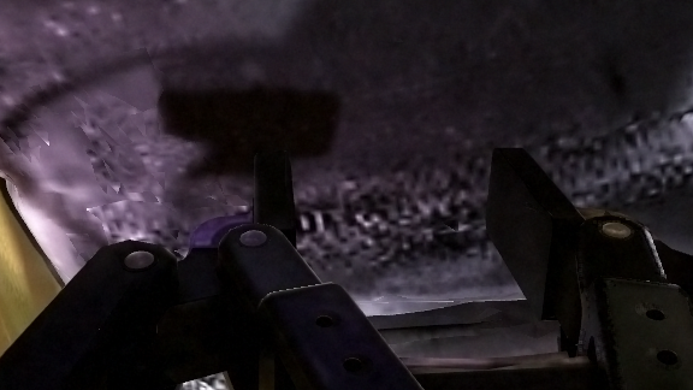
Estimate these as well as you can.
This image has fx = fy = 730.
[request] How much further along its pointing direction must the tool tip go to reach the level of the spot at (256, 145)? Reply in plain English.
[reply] 45mm along the approach axis.
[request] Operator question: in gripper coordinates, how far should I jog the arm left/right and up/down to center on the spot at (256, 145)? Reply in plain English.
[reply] The alignment correction needed for the spot at (256, 145) in the end effector's frame is 30mm to the left and 12mm down.
